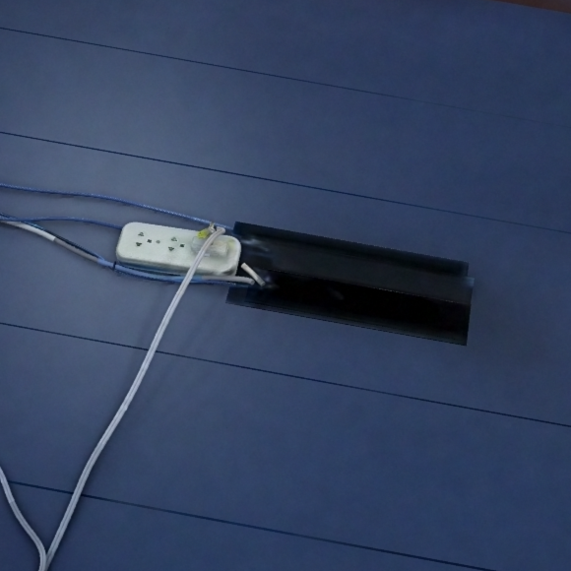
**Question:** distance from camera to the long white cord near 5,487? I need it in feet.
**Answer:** approximately 4.6 feet

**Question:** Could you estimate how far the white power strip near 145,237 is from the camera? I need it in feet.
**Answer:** approximately 5.3 feet

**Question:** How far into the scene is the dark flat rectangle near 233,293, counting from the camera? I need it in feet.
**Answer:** approximately 5.3 feet

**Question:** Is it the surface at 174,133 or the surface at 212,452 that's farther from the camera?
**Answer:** the surface at 174,133

